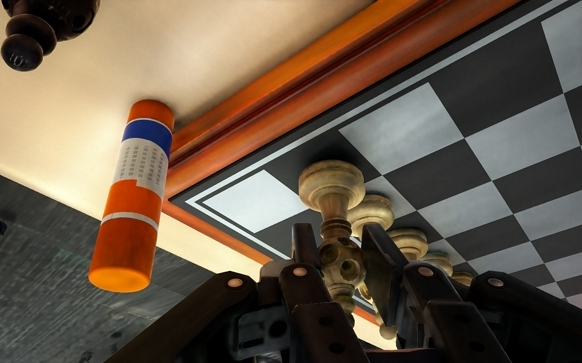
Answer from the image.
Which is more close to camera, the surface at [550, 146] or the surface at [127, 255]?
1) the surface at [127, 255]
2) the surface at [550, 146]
1)
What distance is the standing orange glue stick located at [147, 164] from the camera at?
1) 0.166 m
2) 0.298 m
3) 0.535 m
1)
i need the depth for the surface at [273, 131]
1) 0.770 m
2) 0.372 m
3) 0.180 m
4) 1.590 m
3)
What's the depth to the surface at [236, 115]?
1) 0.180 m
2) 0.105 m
1)
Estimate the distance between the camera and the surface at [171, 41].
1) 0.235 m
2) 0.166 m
2)
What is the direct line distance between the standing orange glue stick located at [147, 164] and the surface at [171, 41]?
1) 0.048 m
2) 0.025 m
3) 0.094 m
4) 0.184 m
1)
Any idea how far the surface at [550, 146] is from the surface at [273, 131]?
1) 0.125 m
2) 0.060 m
1)
